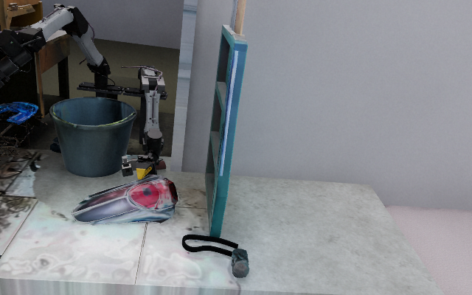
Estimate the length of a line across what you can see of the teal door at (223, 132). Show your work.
Real size ≈ 68.5 cm
Opposite edges: (211, 236), (235, 33)
Size in pixels = √((235 - 211)² + (236 - 33)²) = 204 px
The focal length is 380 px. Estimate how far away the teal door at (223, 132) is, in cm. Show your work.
Depth = focal length × real size / size in pixels = 380 × 68.5 / 204 = 127.6 cm
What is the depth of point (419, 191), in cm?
193.7
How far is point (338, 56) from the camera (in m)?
1.60
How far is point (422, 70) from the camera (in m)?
1.67
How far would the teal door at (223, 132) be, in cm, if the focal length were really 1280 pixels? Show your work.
Depth = focal length × real size / size in pixels = 1280 × 68.5 / 204 = 429.8 cm
